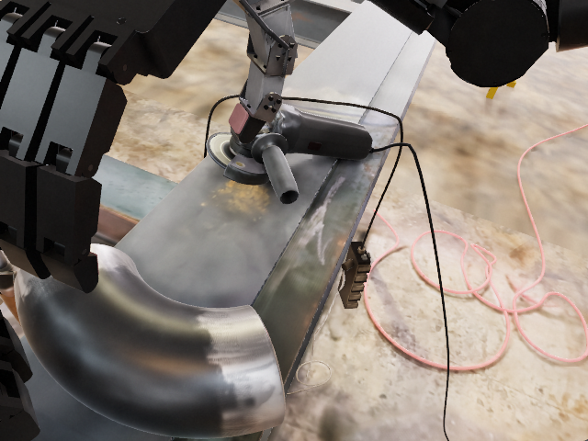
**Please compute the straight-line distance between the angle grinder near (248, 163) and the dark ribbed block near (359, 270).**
About 60.4 cm

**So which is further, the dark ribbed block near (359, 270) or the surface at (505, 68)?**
The dark ribbed block near (359, 270)

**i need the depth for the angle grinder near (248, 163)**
About 61.7 cm

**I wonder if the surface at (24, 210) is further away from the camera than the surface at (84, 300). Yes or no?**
No

